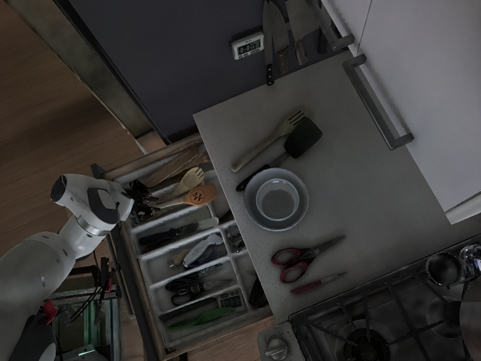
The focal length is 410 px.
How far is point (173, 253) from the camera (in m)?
1.319
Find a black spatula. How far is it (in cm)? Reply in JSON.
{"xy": [307, 138], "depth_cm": 116.7}
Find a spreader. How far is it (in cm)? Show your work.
Position in the image: (148, 239)
Endpoints: (139, 242), (218, 219)
Apparent size = sqrt((218 - 139)**2 + (242 - 219)**2) = 82 px
Actual size ~ 27.5 cm
Depth = focal length * actual size / apparent size = 410 * 27.5 / 82 = 137.5 cm
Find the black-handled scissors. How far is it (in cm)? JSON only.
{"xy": [212, 284], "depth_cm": 126.6}
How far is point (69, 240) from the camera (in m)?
0.983
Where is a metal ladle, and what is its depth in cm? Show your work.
Position in the image: (449, 271)
Endpoints: (433, 283), (460, 260)
Apparent size = sqrt((460 - 433)**2 + (283 - 260)**2) = 35 px
Actual size ~ 5.8 cm
Depth = focal length * actual size / apparent size = 410 * 5.8 / 35 = 67.9 cm
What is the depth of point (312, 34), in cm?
113.2
